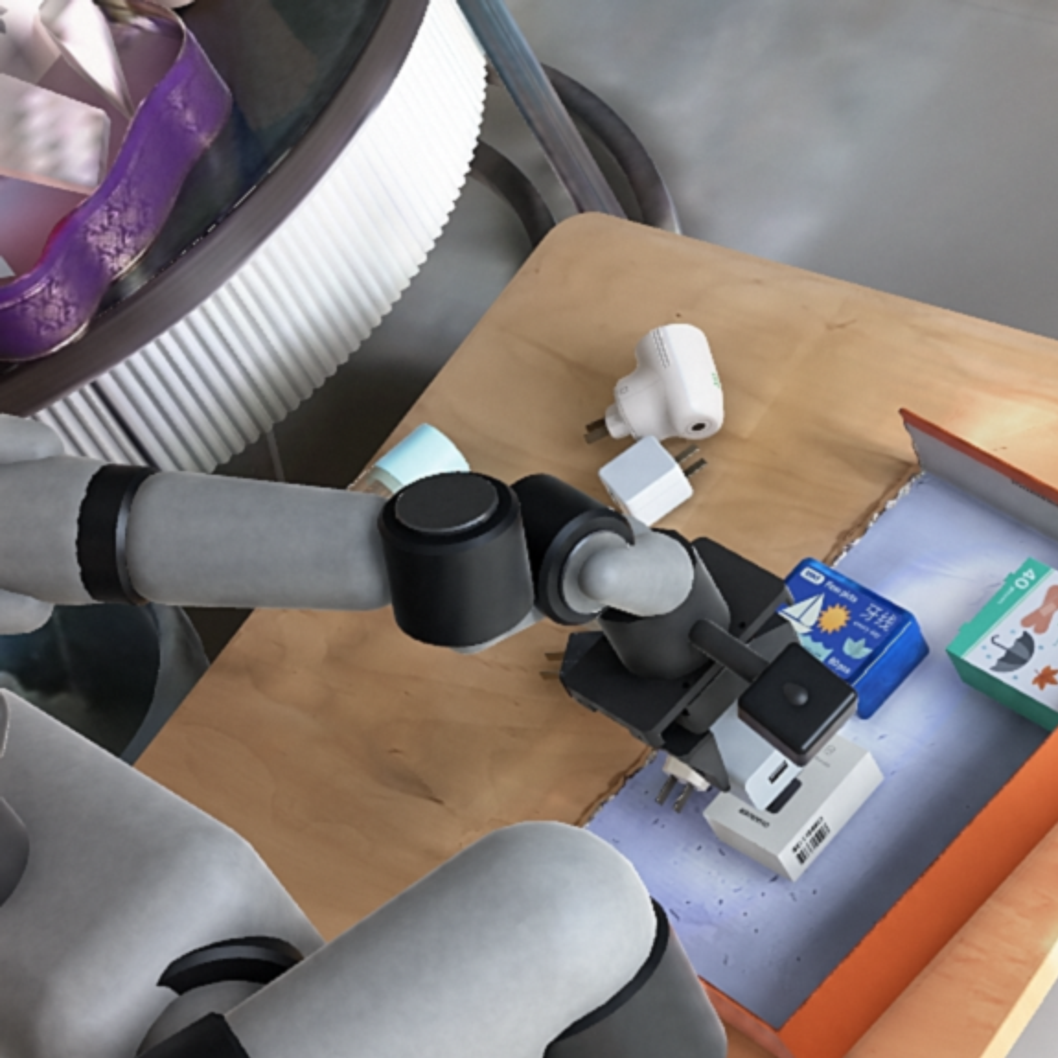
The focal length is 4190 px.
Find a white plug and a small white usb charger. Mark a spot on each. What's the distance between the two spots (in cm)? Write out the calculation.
White plug: at (665, 398), depth ≈ 230.4 cm
Small white usb charger: at (643, 479), depth ≈ 229.0 cm
Gap in the image plane ≈ 4.6 cm
Depth gap = 230.4 - 229.0 = 1.4 cm
Straight-line distance = sqrt(gap in the image plane^2 + depth gap^2) = sqrt(4.6^2 + 1.4^2) = 4.8 cm
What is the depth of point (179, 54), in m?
2.52
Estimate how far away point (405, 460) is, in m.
2.35
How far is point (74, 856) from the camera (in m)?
1.52
